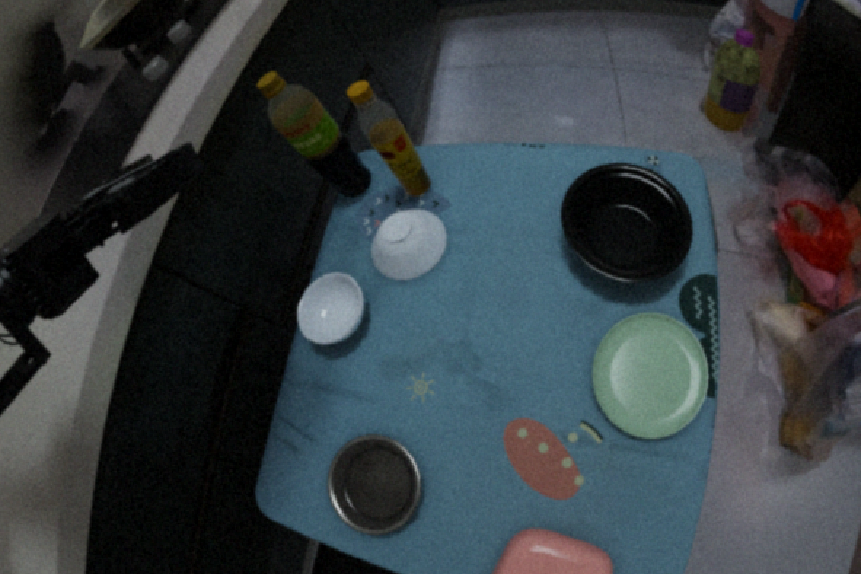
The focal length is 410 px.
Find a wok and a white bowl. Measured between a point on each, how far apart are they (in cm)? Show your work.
Wok: at (112, 29), depth ≈ 50.4 cm
White bowl: at (332, 319), depth ≈ 56.3 cm
Gap across the image ≈ 69.2 cm
Depth gap = 56.3 − 50.4 = 5.9 cm
Straight-line distance = √(gap across the image² + depth gap²) = √(69.2² + 5.9²) = 69.5 cm
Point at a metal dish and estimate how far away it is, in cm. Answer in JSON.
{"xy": [356, 493], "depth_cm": 48.0}
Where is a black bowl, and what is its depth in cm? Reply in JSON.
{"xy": [619, 213], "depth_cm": 43.6}
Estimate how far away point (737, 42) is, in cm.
55.1
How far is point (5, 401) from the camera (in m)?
0.189
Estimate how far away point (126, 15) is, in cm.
48.8
